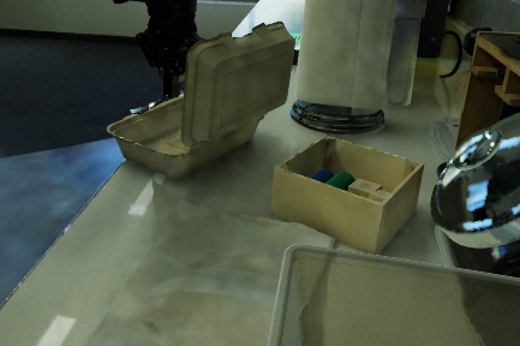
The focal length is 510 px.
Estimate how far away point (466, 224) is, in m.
0.37
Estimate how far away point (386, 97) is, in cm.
89.8
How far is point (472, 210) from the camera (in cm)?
37.7
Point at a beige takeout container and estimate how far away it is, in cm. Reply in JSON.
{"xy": [216, 83], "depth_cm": 61.8}
